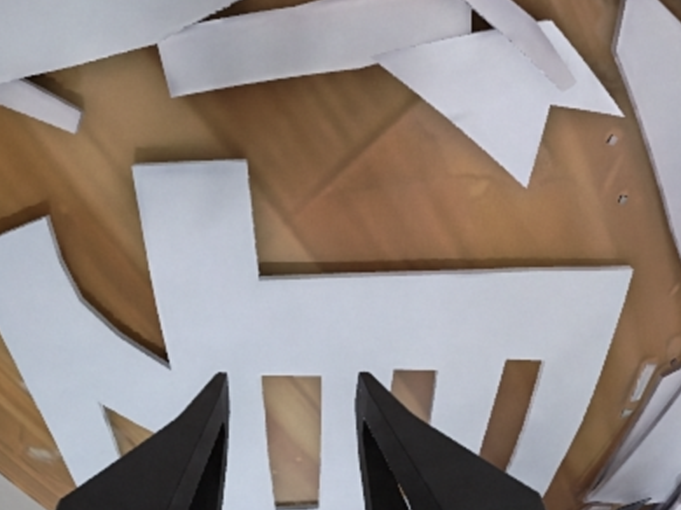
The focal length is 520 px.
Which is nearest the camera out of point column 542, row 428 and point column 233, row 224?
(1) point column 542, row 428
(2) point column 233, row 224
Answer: 2
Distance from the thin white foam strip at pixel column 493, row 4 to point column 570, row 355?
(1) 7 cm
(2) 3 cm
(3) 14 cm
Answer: 3
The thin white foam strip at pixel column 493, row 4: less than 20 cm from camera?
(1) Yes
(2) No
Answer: 1
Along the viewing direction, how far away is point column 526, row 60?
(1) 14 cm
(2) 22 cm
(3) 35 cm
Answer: 1
